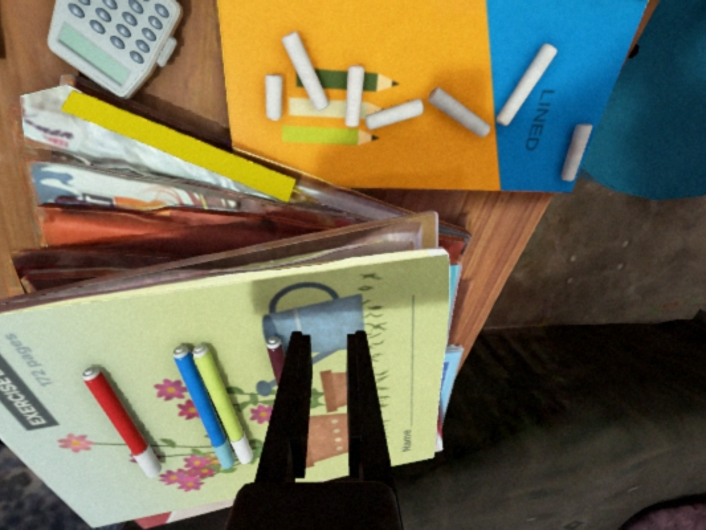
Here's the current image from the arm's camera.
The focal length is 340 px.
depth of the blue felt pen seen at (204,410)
7.1 in

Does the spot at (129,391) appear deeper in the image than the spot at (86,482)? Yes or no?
No

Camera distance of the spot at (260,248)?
7.0 in

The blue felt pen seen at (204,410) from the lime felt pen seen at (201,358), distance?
1.4 in

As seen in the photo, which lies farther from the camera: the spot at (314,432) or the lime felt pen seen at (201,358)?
The spot at (314,432)

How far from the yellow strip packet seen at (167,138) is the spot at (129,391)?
5.3 in

